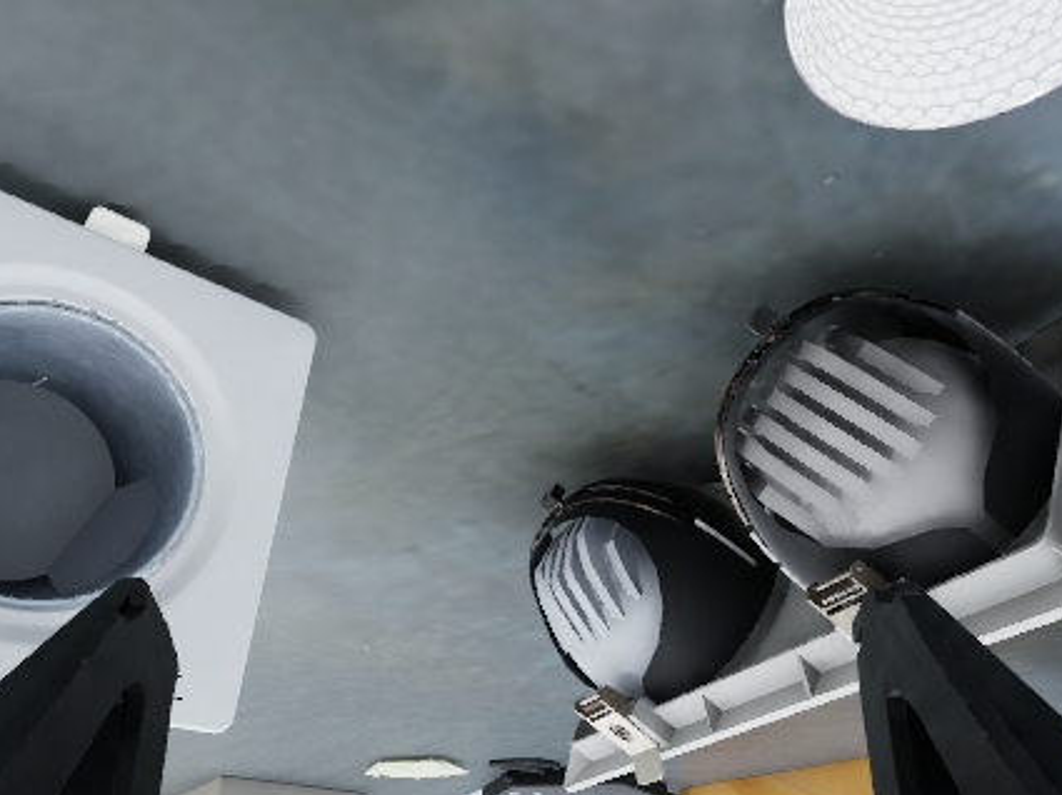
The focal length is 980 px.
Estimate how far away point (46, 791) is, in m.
0.096
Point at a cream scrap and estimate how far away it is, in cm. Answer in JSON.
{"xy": [398, 771], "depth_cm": 92.4}
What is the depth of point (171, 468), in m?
0.313
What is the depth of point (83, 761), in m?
0.116
